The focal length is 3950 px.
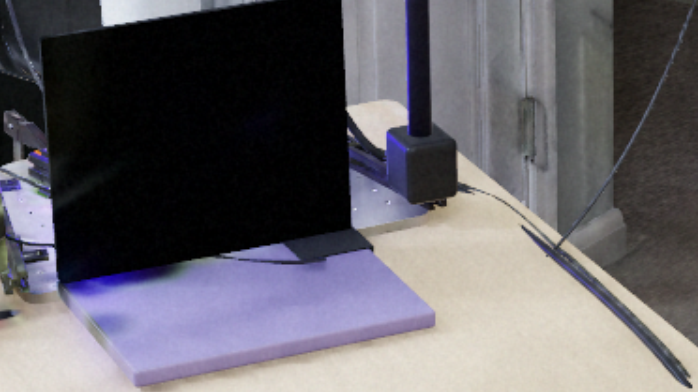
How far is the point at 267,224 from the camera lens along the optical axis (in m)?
4.220

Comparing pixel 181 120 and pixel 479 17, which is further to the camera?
pixel 479 17

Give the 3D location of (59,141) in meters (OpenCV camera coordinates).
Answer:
(-0.301, -0.056, 4.098)

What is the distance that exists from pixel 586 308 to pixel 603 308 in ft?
0.058

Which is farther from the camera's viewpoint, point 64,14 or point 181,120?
point 64,14

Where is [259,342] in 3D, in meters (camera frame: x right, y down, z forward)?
(-0.091, 0.149, 4.010)

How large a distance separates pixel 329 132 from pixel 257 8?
168mm

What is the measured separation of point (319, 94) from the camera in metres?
4.192

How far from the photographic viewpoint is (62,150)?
4103mm

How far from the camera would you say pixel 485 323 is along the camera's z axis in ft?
13.388

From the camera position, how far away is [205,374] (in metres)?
3.999

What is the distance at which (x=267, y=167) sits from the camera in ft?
13.770

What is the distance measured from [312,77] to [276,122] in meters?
0.061

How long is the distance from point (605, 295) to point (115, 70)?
56.0 centimetres

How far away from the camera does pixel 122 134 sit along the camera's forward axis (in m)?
4.121

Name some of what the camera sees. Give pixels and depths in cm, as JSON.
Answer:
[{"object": "bar clamp", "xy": [17, 126], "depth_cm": 454.5}]

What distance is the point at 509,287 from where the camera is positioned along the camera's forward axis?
13.648ft
